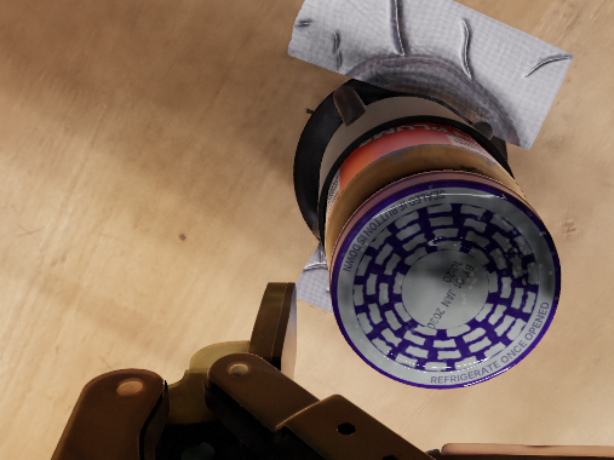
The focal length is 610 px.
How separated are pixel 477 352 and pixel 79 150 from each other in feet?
0.723

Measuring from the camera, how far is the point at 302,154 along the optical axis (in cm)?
29.7

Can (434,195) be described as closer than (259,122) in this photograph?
Yes

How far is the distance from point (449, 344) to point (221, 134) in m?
0.167

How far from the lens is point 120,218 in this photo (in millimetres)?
316

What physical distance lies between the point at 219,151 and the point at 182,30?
5.9cm

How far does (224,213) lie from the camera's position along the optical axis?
312 millimetres

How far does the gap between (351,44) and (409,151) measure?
109 mm

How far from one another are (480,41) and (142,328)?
0.229 m

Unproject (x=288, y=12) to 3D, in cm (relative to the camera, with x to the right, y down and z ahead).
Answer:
(-0.8, -9.9, 27.8)

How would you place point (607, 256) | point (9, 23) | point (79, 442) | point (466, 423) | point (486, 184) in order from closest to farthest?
point (79, 442), point (486, 184), point (9, 23), point (607, 256), point (466, 423)

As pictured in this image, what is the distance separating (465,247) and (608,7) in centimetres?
17.2

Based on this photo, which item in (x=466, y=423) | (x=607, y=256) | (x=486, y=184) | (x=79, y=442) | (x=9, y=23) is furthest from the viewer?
(x=466, y=423)

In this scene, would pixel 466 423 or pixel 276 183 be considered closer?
pixel 276 183

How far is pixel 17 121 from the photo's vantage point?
30.3cm

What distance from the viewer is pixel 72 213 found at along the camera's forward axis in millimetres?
317

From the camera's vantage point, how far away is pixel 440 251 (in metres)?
0.169

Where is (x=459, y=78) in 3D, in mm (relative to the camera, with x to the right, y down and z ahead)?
(71, -71, 279)

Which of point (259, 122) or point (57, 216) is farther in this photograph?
point (57, 216)

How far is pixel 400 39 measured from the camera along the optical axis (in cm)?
27.7

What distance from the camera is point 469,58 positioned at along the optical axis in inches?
11.01

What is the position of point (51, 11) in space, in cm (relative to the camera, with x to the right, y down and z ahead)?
(-11.8, -10.1, 28.5)

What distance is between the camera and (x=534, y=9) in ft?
0.890
